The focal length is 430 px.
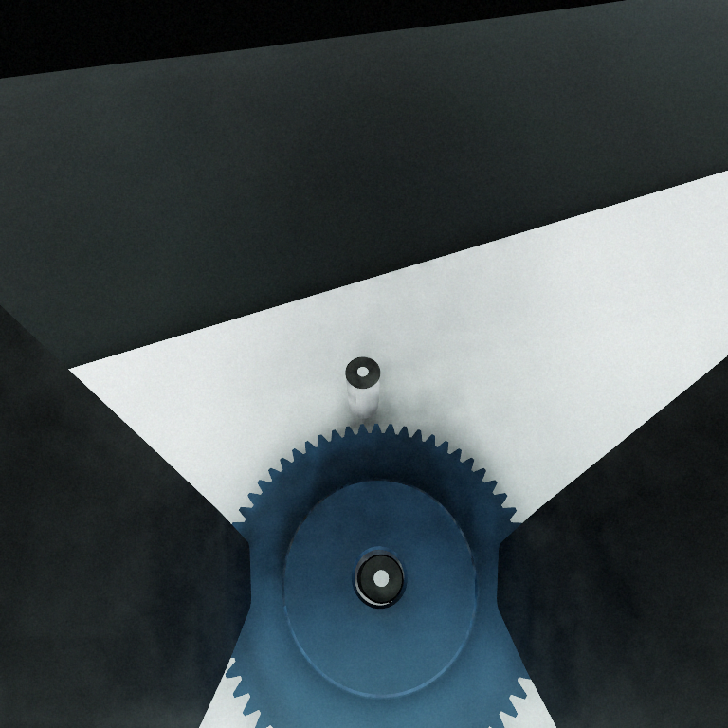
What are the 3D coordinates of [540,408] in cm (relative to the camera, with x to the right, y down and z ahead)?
(4.5, 1.1, 10.8)

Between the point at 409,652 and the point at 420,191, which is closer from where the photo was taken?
the point at 409,652

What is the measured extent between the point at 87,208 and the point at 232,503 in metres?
0.12

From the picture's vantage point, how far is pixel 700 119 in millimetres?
172

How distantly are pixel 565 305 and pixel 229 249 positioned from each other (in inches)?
4.21

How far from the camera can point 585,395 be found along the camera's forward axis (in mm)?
110

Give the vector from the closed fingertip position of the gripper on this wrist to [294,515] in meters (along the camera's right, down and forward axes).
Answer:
(-0.016, -0.005, 0.013)

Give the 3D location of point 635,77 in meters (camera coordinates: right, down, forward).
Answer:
(0.119, -0.126, 0.187)

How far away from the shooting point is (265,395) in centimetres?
11.1

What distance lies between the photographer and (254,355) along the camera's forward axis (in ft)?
0.38

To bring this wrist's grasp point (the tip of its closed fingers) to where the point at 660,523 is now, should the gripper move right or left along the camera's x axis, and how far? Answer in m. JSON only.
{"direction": "right", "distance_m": 0.023}

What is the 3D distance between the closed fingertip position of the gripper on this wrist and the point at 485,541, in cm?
2.5

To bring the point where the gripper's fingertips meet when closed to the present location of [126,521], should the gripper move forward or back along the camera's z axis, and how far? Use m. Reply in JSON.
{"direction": "back", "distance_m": 0.037}

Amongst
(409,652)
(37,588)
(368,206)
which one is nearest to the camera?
(37,588)

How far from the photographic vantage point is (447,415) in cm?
10.8

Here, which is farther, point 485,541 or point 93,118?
point 93,118

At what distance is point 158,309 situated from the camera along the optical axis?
0.13 metres

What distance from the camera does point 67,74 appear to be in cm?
19.3

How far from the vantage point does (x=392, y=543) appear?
0.07 meters

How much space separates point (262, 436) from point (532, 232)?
0.10 metres

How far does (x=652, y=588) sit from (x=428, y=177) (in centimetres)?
15.0

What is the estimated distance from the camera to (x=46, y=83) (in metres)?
0.19

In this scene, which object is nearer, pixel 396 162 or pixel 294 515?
pixel 294 515

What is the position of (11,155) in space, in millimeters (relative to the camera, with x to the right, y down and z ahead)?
(-137, -81, 166)

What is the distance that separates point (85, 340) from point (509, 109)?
7.12 inches

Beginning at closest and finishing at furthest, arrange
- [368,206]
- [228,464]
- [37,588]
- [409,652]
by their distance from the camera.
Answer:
1. [37,588]
2. [409,652]
3. [228,464]
4. [368,206]

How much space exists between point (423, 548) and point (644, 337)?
8.9cm
